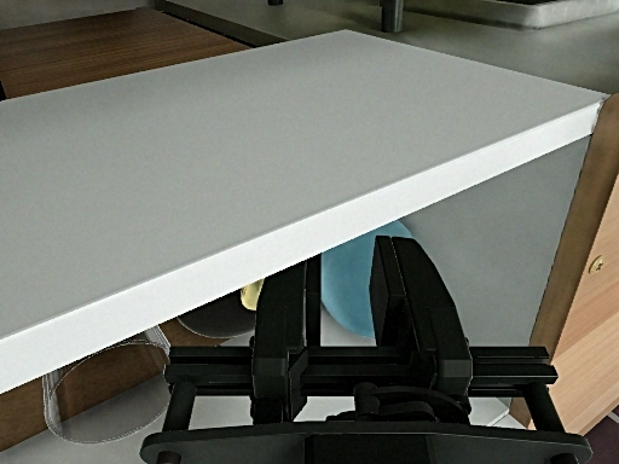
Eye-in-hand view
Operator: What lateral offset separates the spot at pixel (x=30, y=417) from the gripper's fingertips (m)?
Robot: 0.148 to the left
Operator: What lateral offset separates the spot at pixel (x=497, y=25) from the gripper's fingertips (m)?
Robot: 0.111 to the right
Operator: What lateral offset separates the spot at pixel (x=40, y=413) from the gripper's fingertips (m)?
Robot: 0.145 to the left
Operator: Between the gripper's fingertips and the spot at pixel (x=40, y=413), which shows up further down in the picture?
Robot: the spot at pixel (x=40, y=413)
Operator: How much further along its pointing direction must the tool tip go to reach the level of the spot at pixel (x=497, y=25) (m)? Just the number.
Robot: 0.212
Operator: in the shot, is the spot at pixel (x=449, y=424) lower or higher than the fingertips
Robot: lower
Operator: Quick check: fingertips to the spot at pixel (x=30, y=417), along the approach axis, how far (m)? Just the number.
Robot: 0.006
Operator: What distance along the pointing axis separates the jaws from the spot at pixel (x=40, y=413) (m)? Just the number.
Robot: 0.008
